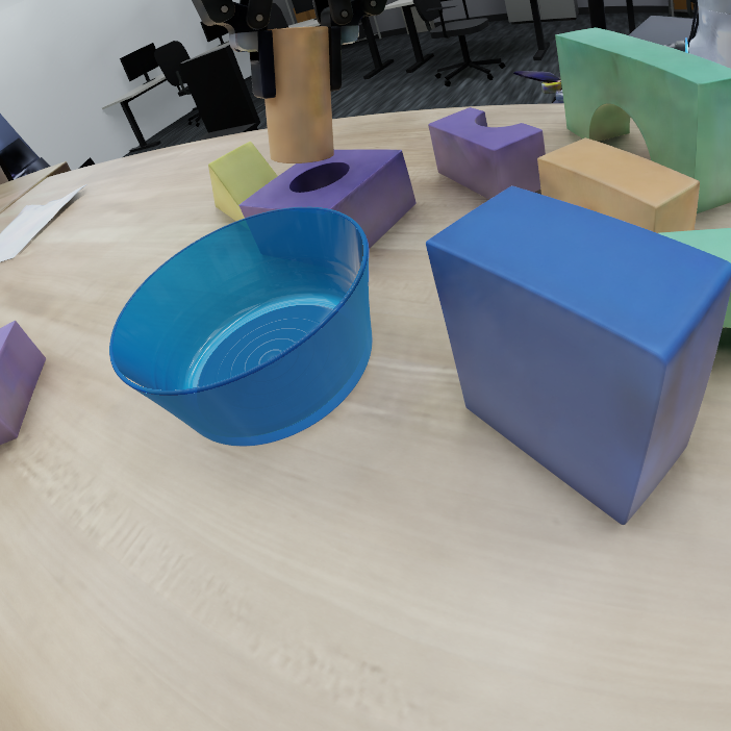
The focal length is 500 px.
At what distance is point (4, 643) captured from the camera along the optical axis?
15.7 centimetres

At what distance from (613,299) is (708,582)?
0.093 meters

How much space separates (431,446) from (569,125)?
0.284m

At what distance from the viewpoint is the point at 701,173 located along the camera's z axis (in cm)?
20.1

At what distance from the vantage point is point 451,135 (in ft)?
0.918

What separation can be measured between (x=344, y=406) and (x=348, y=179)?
0.137 metres

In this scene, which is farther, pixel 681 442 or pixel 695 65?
pixel 695 65

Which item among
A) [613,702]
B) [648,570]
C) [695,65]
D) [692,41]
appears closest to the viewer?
[613,702]

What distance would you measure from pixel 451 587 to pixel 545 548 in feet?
0.101

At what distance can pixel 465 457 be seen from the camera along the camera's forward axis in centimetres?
17.1

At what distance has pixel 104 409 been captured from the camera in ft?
0.814

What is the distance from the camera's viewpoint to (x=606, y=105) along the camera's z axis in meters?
0.268

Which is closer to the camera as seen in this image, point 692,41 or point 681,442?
point 681,442

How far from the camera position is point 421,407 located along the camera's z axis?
0.192 metres

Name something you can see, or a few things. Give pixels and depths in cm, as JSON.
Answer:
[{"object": "blue bowl", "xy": [238, 313], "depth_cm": 26.1}, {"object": "purple block", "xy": [7, 366], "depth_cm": 26.2}, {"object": "orange cylinder", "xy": [305, 122], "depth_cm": 24.4}, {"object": "bigger green arch", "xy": [674, 114], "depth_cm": 19.6}, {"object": "blue block", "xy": [606, 418], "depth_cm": 11.0}, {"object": "white paper sheet", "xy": [22, 233], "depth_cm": 58.6}]

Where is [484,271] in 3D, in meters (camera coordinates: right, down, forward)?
(0.029, -0.023, 0.118)

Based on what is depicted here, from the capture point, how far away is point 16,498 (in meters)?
0.218

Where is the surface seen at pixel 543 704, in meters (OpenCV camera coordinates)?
(0.045, 0.093, 0.107)
